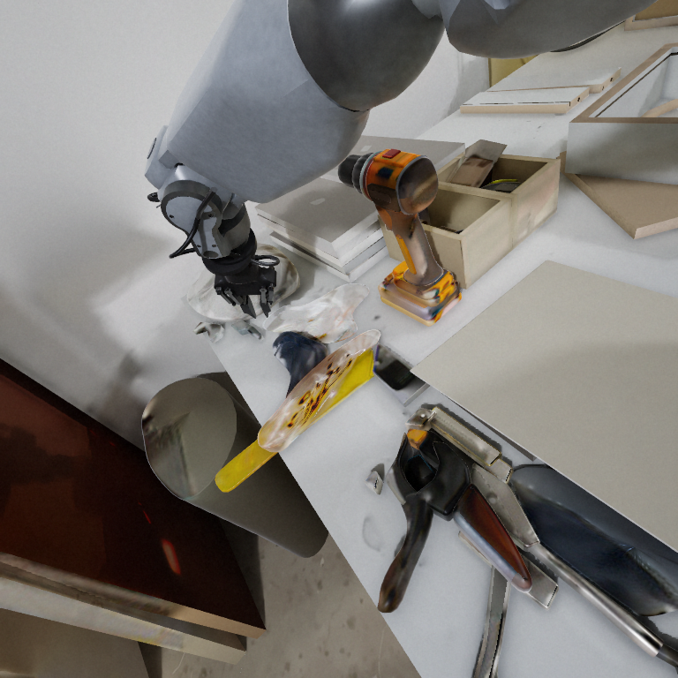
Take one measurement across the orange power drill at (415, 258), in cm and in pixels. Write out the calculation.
True size ≈ 23.6 cm
Opposite edges: (379, 151), (437, 320)
Size in the image = √((437 − 379)² + (320 − 151)²) = 179 px
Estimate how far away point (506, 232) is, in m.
0.548
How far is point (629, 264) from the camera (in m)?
0.484
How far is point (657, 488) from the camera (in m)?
0.293
